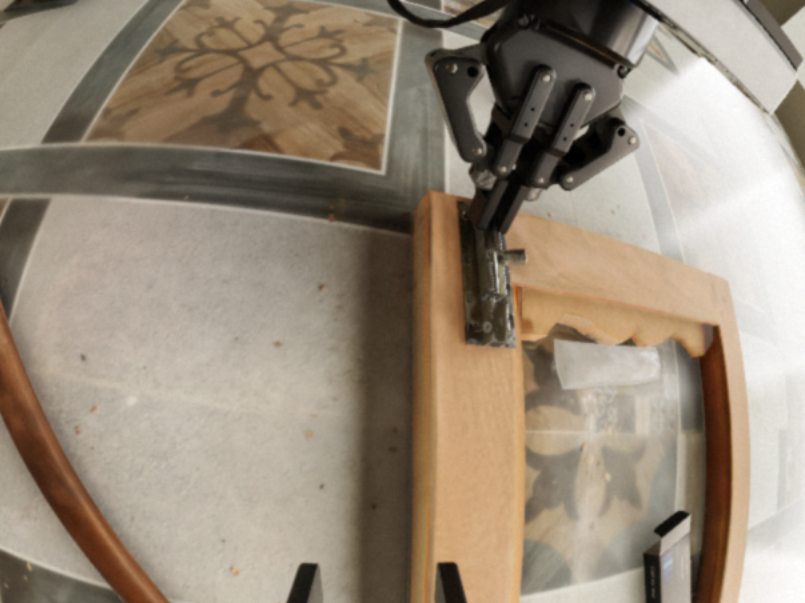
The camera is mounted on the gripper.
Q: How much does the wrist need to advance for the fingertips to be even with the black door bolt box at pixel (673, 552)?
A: 4.4 inches
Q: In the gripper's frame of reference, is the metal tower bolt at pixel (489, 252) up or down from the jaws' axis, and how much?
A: 5.0 inches up
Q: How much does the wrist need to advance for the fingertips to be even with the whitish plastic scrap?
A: 6.2 inches
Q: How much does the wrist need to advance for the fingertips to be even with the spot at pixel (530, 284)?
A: 5.3 inches
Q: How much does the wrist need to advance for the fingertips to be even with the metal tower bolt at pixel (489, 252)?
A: 4.6 inches
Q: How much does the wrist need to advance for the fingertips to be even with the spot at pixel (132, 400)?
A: 3.1 inches
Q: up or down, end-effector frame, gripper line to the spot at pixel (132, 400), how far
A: 1.7 inches up
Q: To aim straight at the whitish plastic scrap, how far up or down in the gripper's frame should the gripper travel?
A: 2.1 inches up
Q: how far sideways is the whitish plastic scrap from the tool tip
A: 7.5 inches right
